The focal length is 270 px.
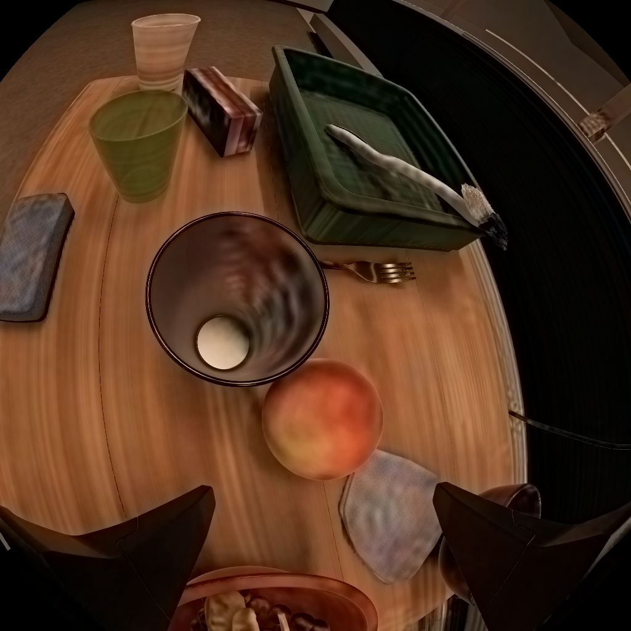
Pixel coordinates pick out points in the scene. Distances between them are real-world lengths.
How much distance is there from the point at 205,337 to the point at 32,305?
0.139m

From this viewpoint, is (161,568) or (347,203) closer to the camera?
(161,568)

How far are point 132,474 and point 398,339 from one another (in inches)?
10.03

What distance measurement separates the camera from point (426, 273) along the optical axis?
0.994 ft

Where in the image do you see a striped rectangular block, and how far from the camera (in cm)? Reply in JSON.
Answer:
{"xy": [228, 112], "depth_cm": 19.6}

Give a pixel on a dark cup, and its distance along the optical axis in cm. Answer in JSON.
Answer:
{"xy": [199, 301], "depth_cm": 15.8}

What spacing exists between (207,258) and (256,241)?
1.08 inches

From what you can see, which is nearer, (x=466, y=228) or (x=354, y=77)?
(x=466, y=228)

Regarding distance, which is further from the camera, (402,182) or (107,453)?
(402,182)

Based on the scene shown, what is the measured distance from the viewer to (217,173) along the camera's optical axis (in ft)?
0.766

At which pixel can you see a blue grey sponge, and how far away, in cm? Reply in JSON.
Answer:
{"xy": [38, 235], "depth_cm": 12.3}

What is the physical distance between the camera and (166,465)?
0.146m

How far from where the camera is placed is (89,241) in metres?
0.165

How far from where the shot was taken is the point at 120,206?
184 mm

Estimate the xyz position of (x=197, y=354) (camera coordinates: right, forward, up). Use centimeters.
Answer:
(-8.2, 17.5, -2.7)

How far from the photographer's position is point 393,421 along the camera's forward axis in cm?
22.5

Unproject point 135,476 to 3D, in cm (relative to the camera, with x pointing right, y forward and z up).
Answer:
(-12.4, 13.3, -11.1)

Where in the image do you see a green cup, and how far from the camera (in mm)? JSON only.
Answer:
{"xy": [146, 121], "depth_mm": 161}

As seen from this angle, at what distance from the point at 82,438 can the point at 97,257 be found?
0.459ft

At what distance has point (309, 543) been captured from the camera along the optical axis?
0.530 feet

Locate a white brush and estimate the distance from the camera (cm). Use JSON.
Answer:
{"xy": [477, 209], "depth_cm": 20.8}

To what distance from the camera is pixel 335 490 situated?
185 millimetres

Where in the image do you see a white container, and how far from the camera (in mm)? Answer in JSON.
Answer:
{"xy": [162, 56], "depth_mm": 182}
